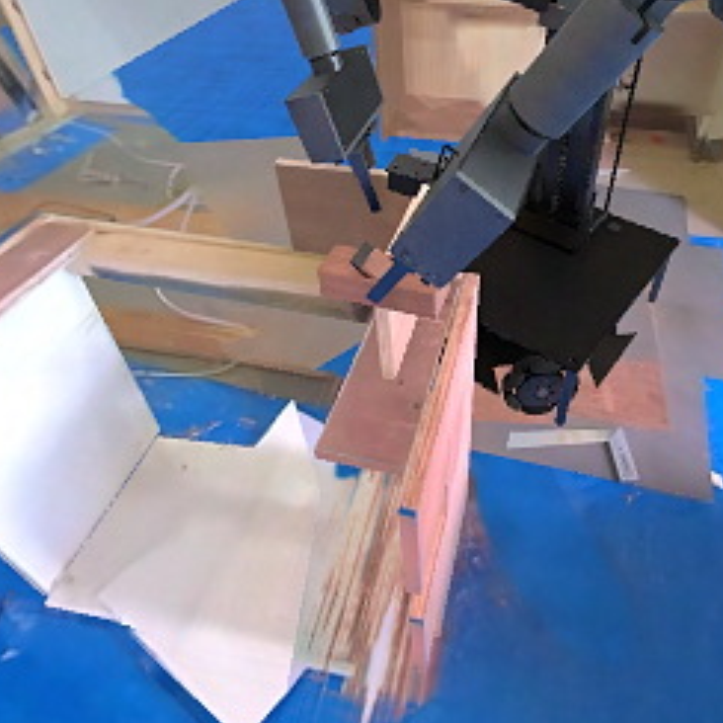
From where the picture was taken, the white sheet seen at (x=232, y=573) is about 1127 mm away.
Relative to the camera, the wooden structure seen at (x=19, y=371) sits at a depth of 999 mm.
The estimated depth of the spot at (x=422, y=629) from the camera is 763 mm.
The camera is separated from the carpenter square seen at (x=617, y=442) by 1223 mm.
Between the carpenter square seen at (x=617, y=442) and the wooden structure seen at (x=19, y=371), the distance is 1154 mm.
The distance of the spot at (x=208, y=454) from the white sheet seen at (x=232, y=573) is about 284 mm.
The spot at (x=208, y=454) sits 1321 mm from the camera.
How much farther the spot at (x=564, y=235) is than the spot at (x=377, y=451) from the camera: 603 mm.
